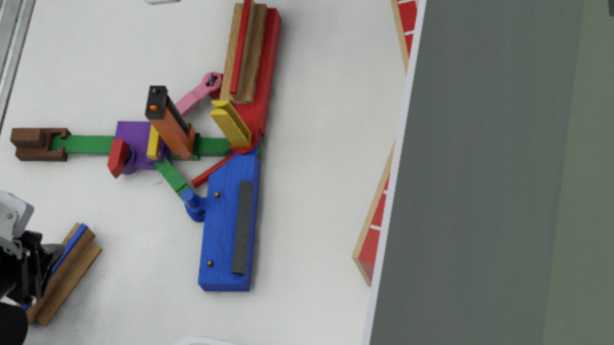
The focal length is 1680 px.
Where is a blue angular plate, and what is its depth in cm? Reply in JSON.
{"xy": [220, 248], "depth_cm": 207.8}
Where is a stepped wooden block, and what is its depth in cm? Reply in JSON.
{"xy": [253, 20], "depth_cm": 219.8}
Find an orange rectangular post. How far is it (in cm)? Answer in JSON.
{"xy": [171, 138], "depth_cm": 211.2}
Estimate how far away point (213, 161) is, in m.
2.169
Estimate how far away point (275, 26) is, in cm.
220.8
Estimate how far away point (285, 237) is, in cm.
210.3
